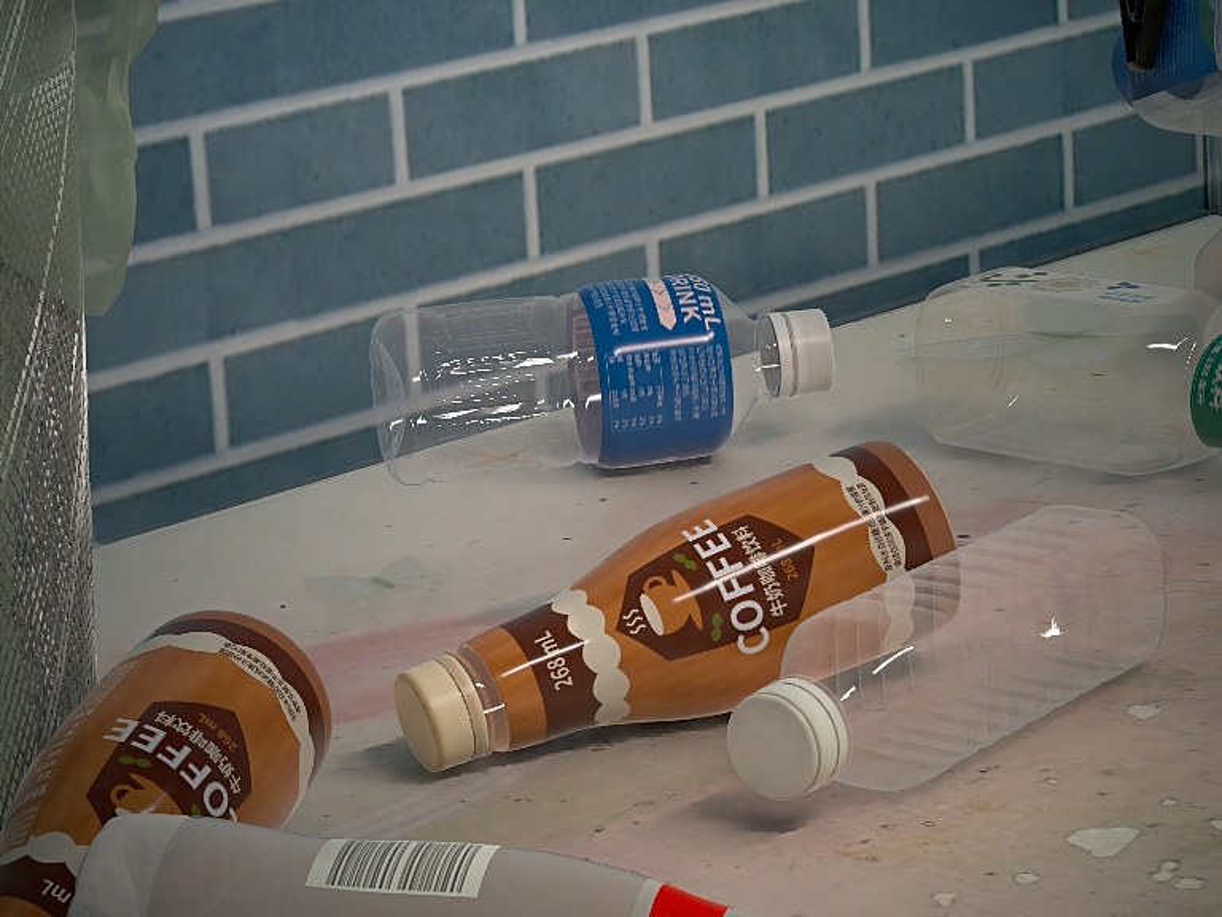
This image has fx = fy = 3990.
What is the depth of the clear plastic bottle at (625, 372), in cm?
139.6
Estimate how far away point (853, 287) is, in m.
1.642
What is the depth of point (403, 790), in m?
1.090
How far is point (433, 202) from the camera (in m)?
1.476
